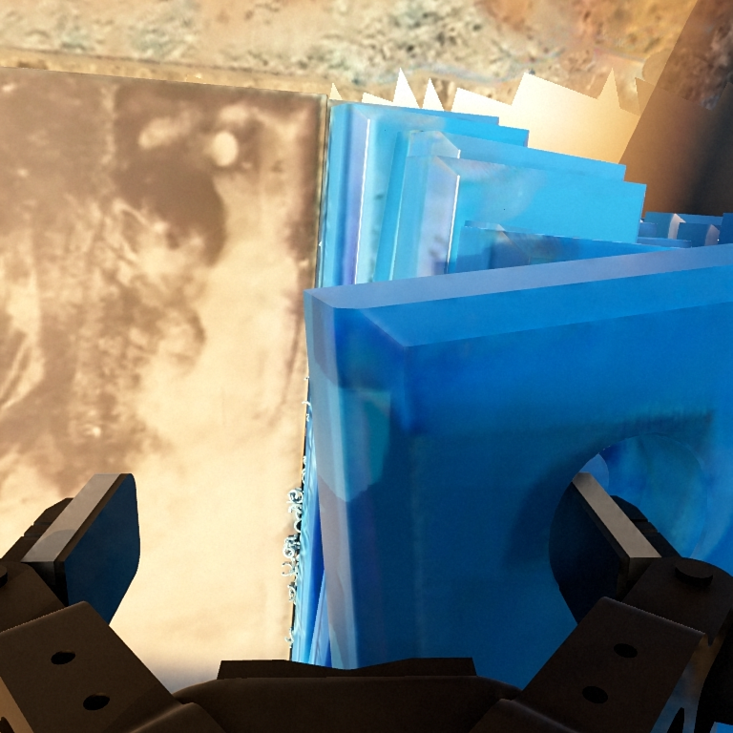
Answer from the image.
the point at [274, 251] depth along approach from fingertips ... 252 mm.
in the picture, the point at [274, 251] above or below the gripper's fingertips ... Above.
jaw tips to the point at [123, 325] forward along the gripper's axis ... 221 mm.
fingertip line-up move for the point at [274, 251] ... Left: 38 mm, then up: 30 mm.
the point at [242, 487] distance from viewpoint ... 413 mm.
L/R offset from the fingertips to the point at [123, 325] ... Left: 113 mm.
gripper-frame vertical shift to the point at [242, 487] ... Down: 106 mm.
